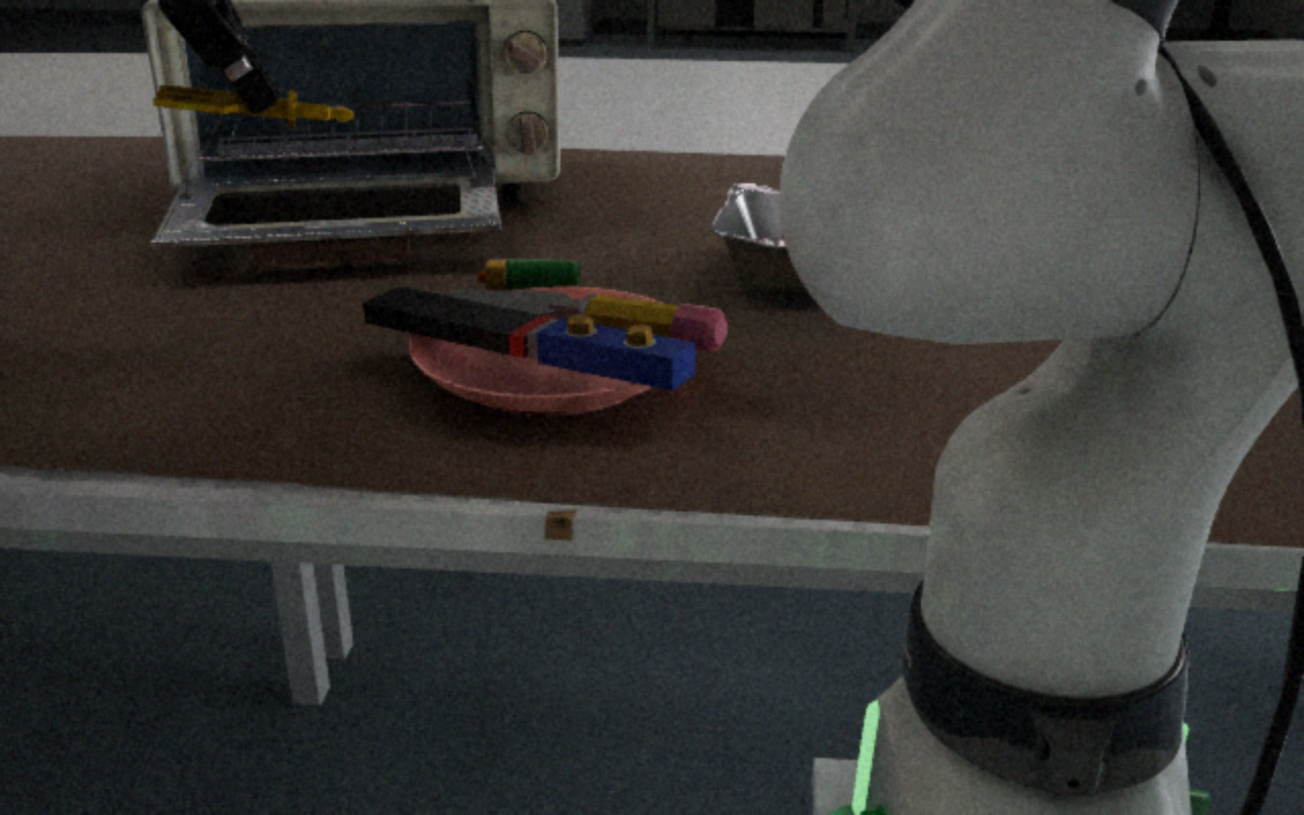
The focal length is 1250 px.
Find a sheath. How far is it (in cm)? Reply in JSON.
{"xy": [414, 316], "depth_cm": 85.9}
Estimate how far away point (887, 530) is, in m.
0.691
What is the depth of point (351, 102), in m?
1.351
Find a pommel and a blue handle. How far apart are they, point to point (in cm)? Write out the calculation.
Pommel: at (701, 333), depth ≈ 81.5 cm
Blue handle: at (610, 359), depth ≈ 79.1 cm
Offset in the image plane ≈ 6.2 cm
Depth offset = 81.5 - 79.1 = 2.4 cm
Distance = √(offset in the image plane² + depth offset²) = √(6.2² + 2.4²) = 6.6 cm
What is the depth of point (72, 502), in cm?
72.8
